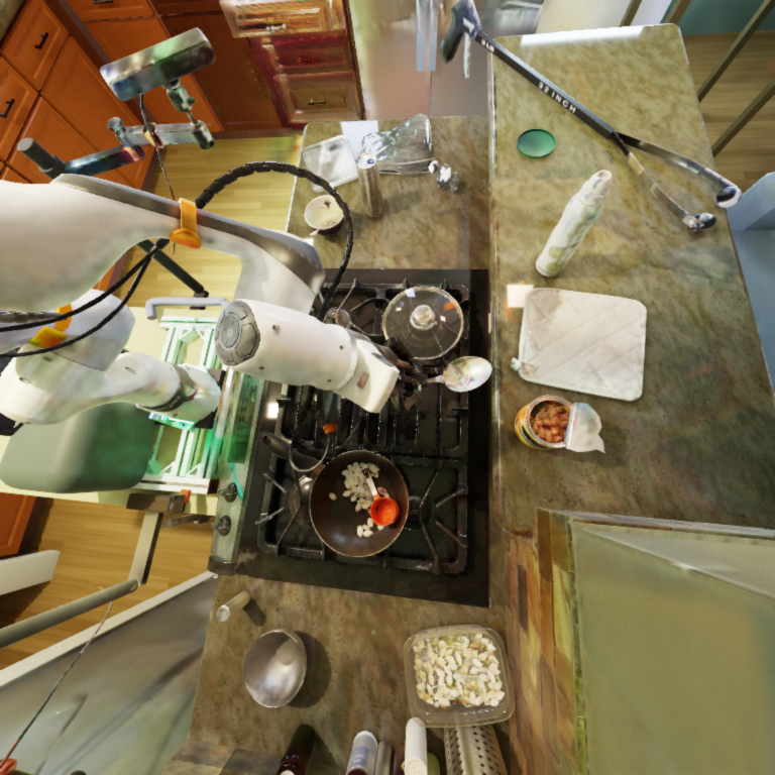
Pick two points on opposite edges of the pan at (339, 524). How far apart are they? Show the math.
Real size ≈ 20.2 cm
Edges: (335, 457), (382, 550)
Size in the image = √((382 - 335)² + (550 - 457)²) = 104 px
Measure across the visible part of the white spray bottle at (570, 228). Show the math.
Real size ≈ 17.2 cm
Edges: (540, 273), (593, 194)
Size in the image = √((593 - 540)² + (273 - 194)²) = 95 px
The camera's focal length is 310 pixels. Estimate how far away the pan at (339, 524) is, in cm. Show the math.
Distance = focal length × real size / size in the image = 310 × 20.2 / 104 = 60.2 cm
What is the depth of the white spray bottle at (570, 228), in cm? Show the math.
Distance = focal length × real size / size in the image = 310 × 17.2 / 95 = 56.1 cm
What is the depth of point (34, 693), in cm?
72.6
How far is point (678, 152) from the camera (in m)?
0.681
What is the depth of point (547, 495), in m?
0.523
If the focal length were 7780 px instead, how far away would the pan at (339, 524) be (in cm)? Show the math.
Distance = focal length × real size / size in the image = 7780 × 20.2 / 104 = 1511.1 cm
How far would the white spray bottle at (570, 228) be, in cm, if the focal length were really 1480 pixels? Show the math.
Distance = focal length × real size / size in the image = 1480 × 17.2 / 95 = 268.0 cm
